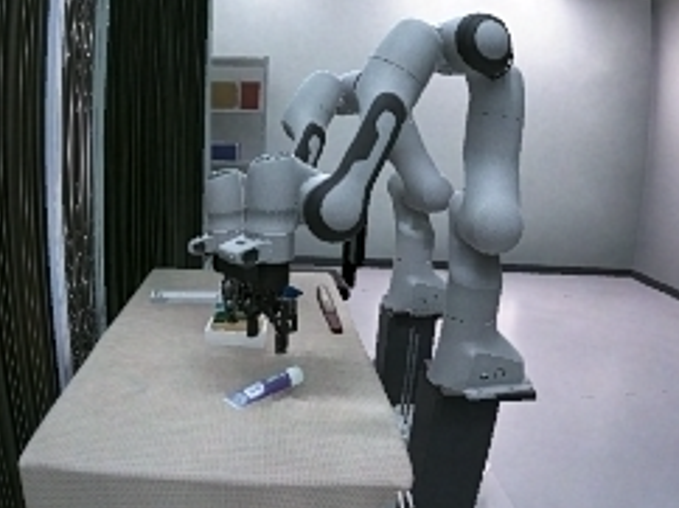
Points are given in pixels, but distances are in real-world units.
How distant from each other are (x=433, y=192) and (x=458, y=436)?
0.624 metres

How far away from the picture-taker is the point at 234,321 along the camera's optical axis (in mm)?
1227

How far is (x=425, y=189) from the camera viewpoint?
4.670 feet

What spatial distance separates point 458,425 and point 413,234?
59.4 centimetres

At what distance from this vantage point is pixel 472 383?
41.56 inches

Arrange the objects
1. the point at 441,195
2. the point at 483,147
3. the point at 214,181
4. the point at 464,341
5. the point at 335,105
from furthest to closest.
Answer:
the point at 441,195 > the point at 335,105 > the point at 214,181 > the point at 464,341 > the point at 483,147

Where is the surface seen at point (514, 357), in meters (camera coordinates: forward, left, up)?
(1.074, -0.355, -0.203)

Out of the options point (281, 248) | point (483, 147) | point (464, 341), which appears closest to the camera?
point (281, 248)

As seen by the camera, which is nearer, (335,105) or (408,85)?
(408,85)

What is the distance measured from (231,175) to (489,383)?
0.686m

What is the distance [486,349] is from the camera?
41.44 inches

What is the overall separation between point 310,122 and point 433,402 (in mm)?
663

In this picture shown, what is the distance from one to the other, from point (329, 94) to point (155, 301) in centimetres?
73.1

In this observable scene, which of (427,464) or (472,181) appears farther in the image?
(427,464)

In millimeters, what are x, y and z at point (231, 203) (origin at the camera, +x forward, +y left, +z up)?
(1174, 230, 109)

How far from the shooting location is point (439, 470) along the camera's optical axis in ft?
3.582

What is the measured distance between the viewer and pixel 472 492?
1.116m

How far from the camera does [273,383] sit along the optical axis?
101.0 cm

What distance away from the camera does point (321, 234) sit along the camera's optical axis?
2.807ft

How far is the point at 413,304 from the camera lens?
1.538 m

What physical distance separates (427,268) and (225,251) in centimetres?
77.8

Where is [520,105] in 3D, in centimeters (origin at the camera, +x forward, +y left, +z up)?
(96.8, -33.6, 27.1)

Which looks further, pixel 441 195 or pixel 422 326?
pixel 422 326
